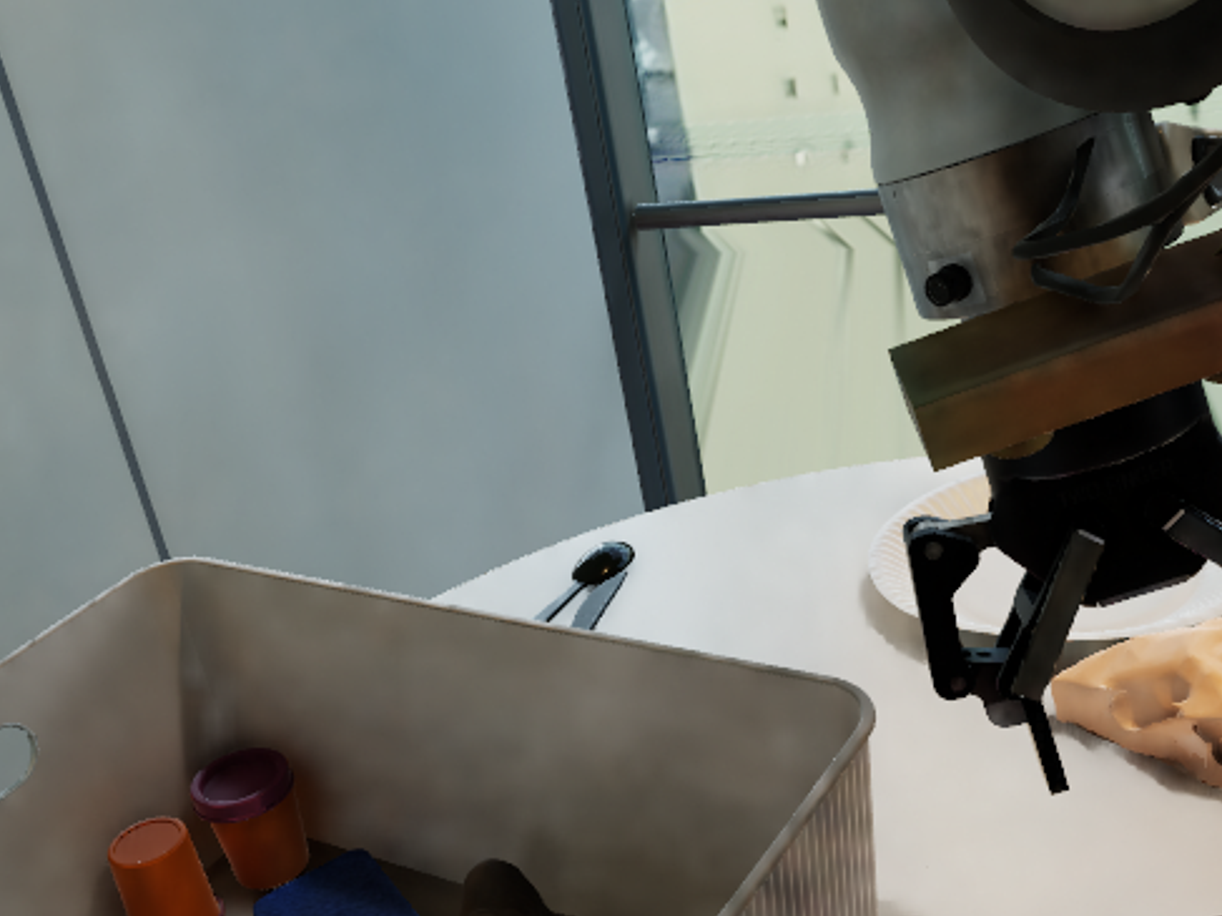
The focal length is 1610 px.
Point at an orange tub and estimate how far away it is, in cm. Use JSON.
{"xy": [156, 857], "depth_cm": 72.0}
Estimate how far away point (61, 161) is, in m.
1.136
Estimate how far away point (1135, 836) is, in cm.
72.6
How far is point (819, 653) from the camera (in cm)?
90.0
